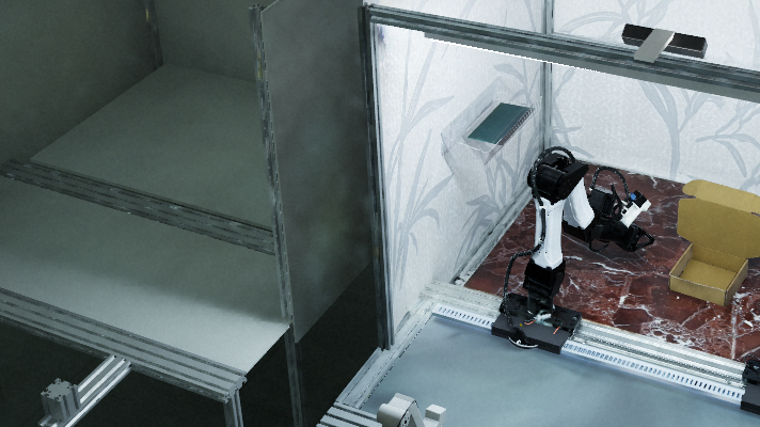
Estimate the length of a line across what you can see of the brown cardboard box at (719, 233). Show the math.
True size: about 29.3 cm
Edges: (702, 299), (732, 188)
Size in pixels = sqrt((732 - 702)^2 + (299 - 188)^2) = 115 px
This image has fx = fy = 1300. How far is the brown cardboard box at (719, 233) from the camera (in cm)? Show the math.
Distance from the camera = focal length * true size / size in pixels = 1300 * 29.3 / 115 = 331.2 cm
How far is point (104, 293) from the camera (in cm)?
341.7
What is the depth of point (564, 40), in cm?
253.9
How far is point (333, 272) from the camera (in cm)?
341.4
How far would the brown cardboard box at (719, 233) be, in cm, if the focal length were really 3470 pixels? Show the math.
Distance from the camera = focal length * true size / size in pixels = 3470 * 29.3 / 115 = 884.1 cm
